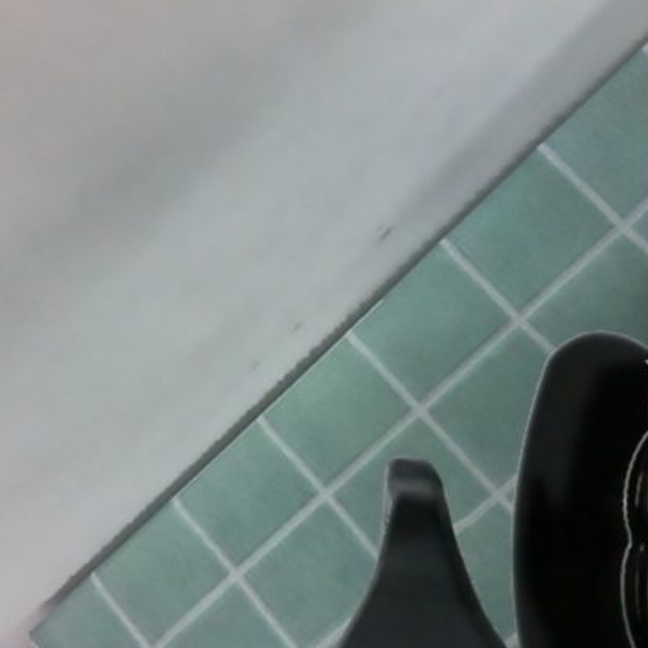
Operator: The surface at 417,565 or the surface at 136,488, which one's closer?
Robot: Comparing how far the surface at 136,488 and the surface at 417,565 are from the camera, the nearer is the surface at 417,565.
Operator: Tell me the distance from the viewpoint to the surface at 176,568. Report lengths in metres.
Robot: The surface at 176,568 has a depth from the camera of 0.283 meters.
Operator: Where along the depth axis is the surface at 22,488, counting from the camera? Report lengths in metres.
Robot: Along the camera's viewing axis, the surface at 22,488 is 0.183 meters out.
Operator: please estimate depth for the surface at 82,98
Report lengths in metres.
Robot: The camera is separated from the surface at 82,98 by 0.092 meters.
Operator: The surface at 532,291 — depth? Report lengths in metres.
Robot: The camera is separated from the surface at 532,291 by 0.262 meters.
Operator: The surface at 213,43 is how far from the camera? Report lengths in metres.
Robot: From the lens, the surface at 213,43 is about 0.102 meters away.
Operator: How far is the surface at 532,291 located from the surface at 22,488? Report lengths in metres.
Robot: The 3D distance between the surface at 532,291 and the surface at 22,488 comes to 0.178 meters.
